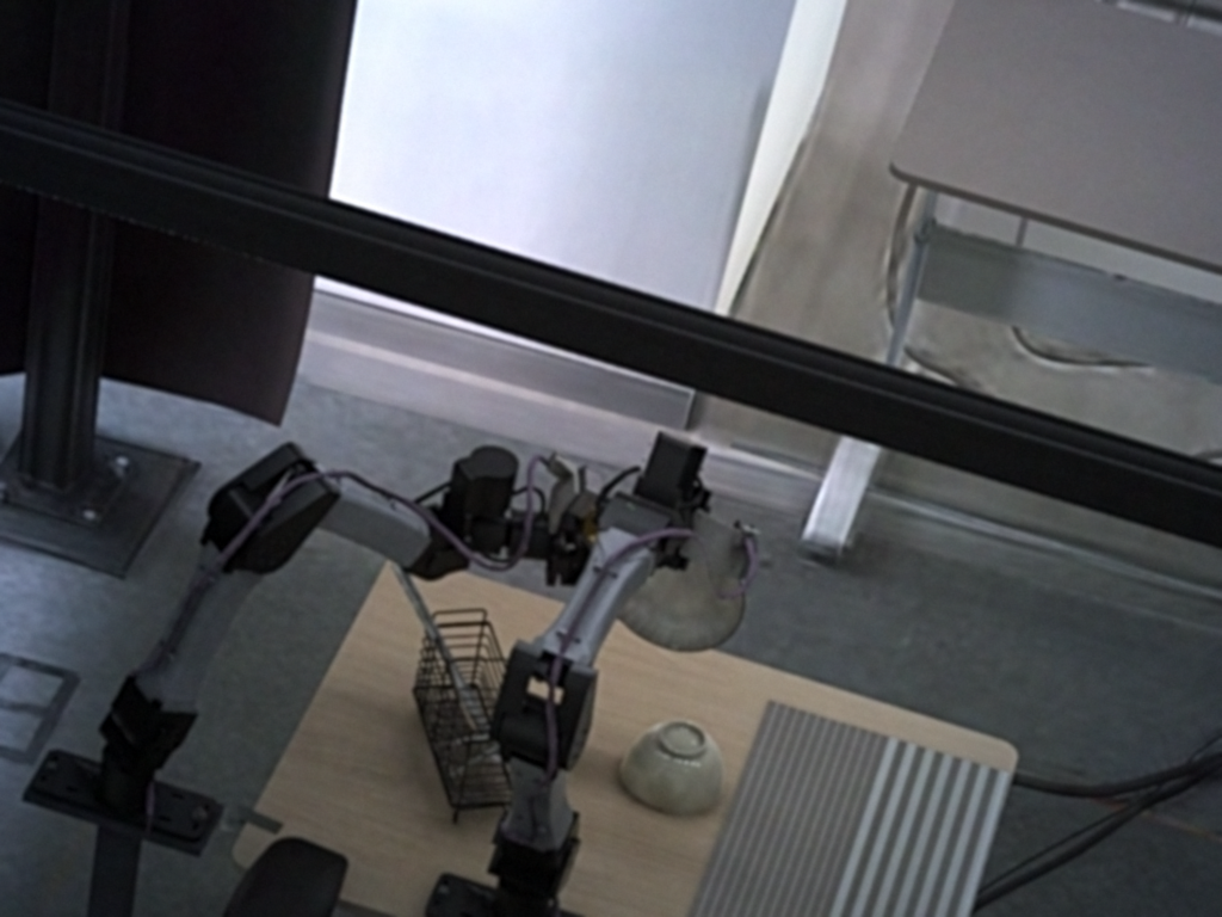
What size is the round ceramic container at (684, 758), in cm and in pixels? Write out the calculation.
Actual span ≈ 11.6 cm
Edge pixels: (640, 735), (712, 806)
Apparent span = √((712 − 640)² + (806 − 735)²) = 101 px
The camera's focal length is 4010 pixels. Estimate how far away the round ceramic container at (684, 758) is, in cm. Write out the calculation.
Depth = focal length × actual span ÷ apparent span = 4010 × 11.6 ÷ 101 = 460.6 cm
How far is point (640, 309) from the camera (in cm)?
268.3
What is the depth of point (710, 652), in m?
4.836
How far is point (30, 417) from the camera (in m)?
5.757
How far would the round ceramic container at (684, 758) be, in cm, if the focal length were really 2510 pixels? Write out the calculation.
Depth = focal length × actual span ÷ apparent span = 2510 × 11.6 ÷ 101 = 288.3 cm
